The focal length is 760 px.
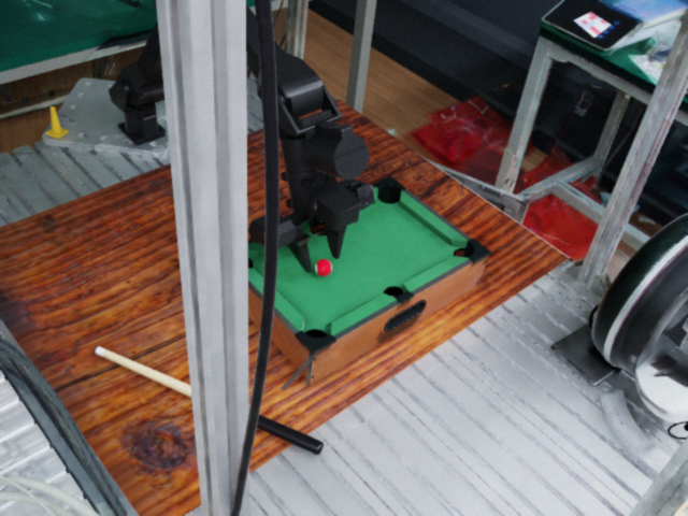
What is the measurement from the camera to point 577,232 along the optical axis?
2.445 metres

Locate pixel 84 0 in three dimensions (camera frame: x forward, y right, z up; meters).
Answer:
(1.808, -0.619, 0.614)

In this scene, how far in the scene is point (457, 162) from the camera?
2.768 m

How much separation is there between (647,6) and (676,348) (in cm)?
140.8

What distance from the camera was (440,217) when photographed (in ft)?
3.990

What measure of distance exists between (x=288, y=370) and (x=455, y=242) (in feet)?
1.104

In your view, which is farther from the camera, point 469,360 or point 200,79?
point 469,360

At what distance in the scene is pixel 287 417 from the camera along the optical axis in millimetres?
989

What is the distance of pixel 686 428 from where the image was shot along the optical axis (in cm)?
94.4

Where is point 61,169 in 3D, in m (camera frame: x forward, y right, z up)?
(1.328, -0.495, 0.155)

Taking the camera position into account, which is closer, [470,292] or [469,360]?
[469,360]

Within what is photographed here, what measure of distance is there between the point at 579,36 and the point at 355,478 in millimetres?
1388

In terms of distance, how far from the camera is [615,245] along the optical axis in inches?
46.38

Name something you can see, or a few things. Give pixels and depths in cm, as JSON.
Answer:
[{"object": "wooden cue stick", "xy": [181, 389], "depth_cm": 99.2}]

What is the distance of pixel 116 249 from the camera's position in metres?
1.190

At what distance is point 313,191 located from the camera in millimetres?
1007

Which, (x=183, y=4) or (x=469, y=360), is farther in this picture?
(x=469, y=360)

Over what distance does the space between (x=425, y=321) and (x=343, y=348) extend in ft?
0.545
